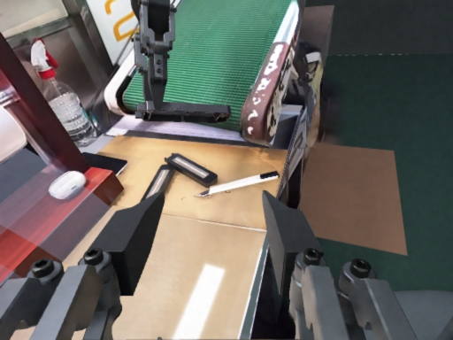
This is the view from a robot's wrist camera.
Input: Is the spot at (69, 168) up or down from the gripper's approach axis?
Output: To aim directly at the spot at (69, 168), the end effector must shift, in its own frame, down.
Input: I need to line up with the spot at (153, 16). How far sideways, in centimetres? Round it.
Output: Roughly 8 centimetres to the left for the spot at (153, 16).
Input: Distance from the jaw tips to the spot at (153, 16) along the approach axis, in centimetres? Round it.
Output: 22 centimetres in the pointing direction.
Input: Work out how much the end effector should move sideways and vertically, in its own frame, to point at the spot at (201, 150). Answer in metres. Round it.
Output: The in-plane displacement from the gripper axis to the spot at (201, 150) amounts to 0.05 metres to the left and 0.12 metres down.
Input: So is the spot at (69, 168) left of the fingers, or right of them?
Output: Looks like left.
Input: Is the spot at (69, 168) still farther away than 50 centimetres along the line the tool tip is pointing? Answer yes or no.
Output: No
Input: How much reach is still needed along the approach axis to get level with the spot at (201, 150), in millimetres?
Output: About 423 millimetres along the axis.
